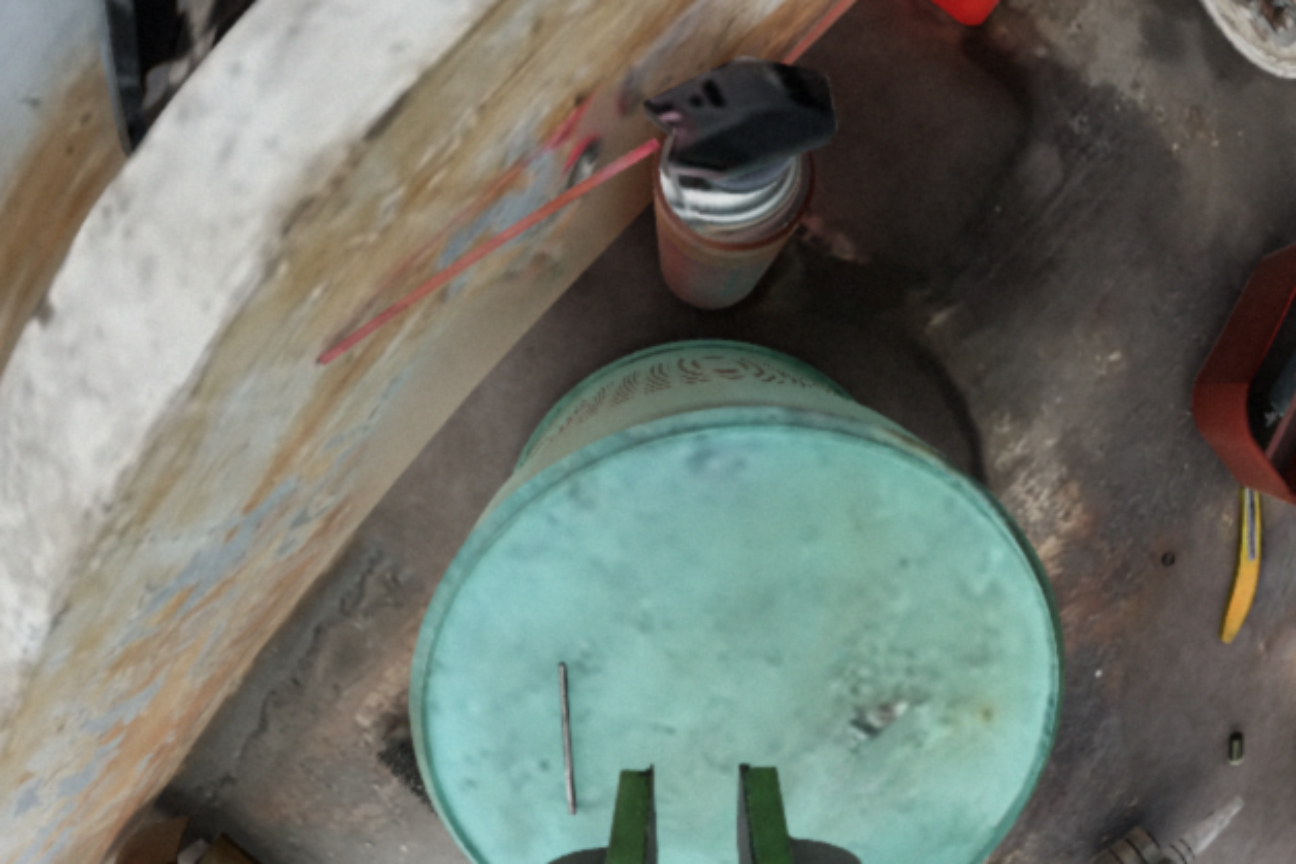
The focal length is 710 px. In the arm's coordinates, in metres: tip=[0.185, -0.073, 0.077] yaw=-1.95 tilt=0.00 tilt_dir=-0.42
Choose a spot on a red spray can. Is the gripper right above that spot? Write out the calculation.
Red spray can: pixel (739, 209)
Spot straight below the gripper: (694, 720)
Error right in the image: about 0.016 m
Error up in the image: about 0.151 m
Image right, in the arm's axes = (cos(yaw), sin(yaw)) = (cos(-1.95), sin(-1.95)) = (-0.370, -0.929)
Image up, in the arm's axes = (-sin(yaw), cos(yaw)) = (0.929, -0.370)
Move = error right * image right + error up * image up = 0.016 * (-0.370, -0.929) + 0.151 * (0.929, -0.370) = (0.134, -0.071) m
Goal = tip + move = (0.185, -0.073) + (0.134, -0.071) = (0.319, -0.144) m
Length of the move = sqrt(0.134^2 + (-0.071)^2) = 0.152 m
Lined up (within 0.02 m)? 0.152 >= 0.02, so no
